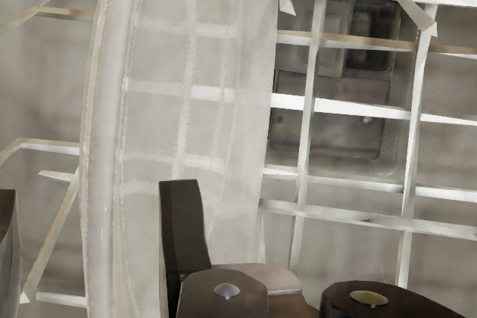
Question: Lateral shift needed to align the end effector with the surface at (x=16, y=23) (cm)? Number only. Positive means right.
Answer: -3.3

Question: Tell me the gap between the fingertips and the surface at (x=472, y=122). Measure in cm. Number only.
Answer: 22.2

Question: What's the remaining forward stroke to the surface at (x=16, y=23) (cm)? Number only.
Answer: 17.6

Question: Please say if the surface at (x=422, y=34) is on the left or right of the tool.
Answer: right

Question: Along the gripper's own up/down axis, how far is the surface at (x=16, y=23) from the gripper's pointing line (cm)? Number only. Use signs: + is up.
Answer: 0.4

Question: How far ahead, along the approach direction, is the surface at (x=422, y=34) from the gripper fingers (cm)? Number only.
Answer: 17.5

